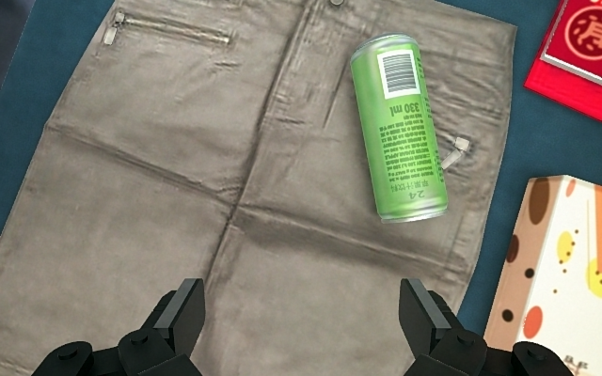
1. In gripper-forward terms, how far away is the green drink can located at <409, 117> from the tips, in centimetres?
Approx. 13.3 cm.
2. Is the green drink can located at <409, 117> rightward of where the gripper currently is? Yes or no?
Yes
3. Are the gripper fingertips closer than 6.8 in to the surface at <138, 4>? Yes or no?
No
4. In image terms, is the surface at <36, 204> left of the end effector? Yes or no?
Yes
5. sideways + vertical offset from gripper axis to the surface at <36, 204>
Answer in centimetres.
Move 24.9 cm to the left and 1.2 cm down.
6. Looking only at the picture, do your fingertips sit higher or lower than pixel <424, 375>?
The fingertips are higher in the picture.
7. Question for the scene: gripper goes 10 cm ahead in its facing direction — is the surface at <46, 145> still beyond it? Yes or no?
Yes
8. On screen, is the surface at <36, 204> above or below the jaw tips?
The surface at <36, 204> appears above the jaw tips in the image.
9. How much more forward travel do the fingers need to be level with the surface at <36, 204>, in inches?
7.0 in more.
